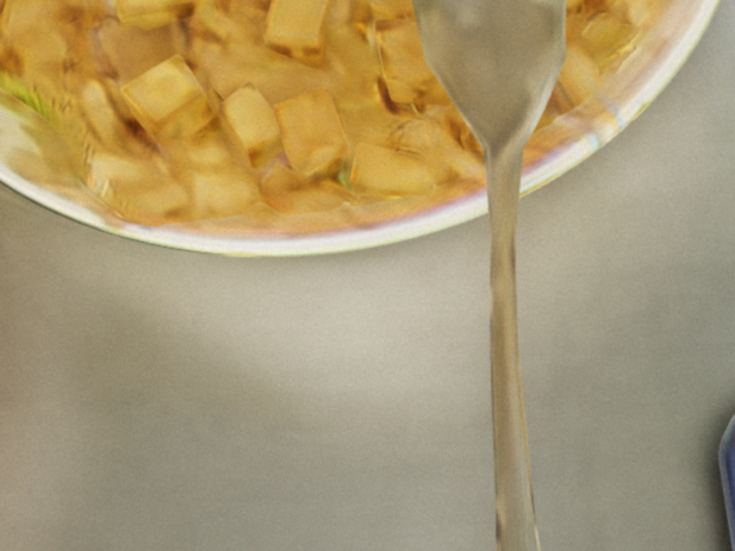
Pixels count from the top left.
Need depth of the surface at (462,229) from the camera.
=> Depth: 35.7 centimetres.
Need depth of the golden food cube at (159,92) from the camera.
=> Depth: 32.8 centimetres.
Need depth of the metal spoon at (505,64) from the camera.
=> Depth: 29.1 centimetres.
Need depth of the surface at (681,86) from the camera.
=> Depth: 37.2 centimetres.
Need depth of the surface at (455,219) from the camera.
=> Depth: 30.4 centimetres.
Need depth of the surface at (149,357) from the camera.
=> Depth: 34.7 centimetres.
